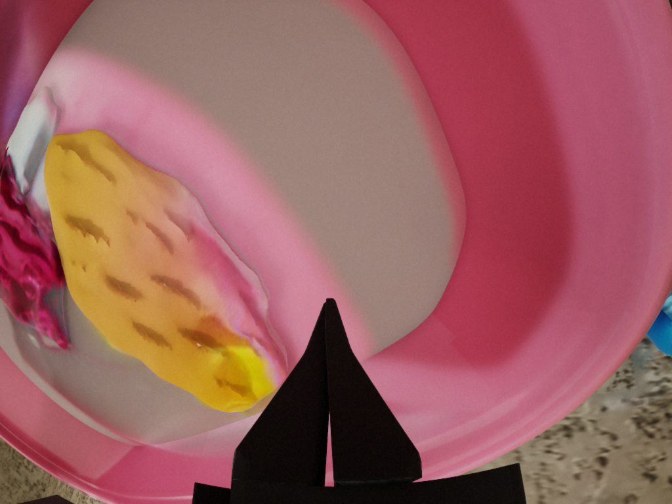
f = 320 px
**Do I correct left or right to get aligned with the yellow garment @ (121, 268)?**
left

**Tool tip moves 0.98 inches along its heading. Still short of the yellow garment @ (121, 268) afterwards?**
yes

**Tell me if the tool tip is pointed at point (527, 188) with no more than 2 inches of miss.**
no

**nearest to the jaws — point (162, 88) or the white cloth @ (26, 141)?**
point (162, 88)

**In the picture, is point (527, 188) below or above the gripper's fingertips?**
above

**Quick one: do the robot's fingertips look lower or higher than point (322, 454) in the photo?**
higher

